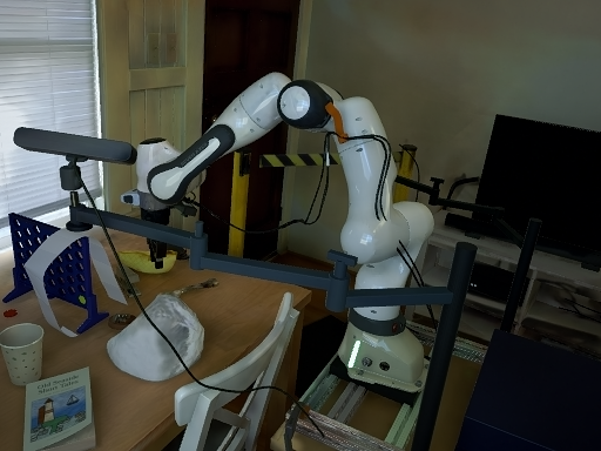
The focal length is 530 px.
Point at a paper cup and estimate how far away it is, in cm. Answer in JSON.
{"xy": [19, 340], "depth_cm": 117.2}
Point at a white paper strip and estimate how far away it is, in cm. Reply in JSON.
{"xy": [101, 261], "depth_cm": 139.2}
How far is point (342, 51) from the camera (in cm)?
300.2
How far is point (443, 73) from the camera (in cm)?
277.3
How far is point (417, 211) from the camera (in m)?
1.156
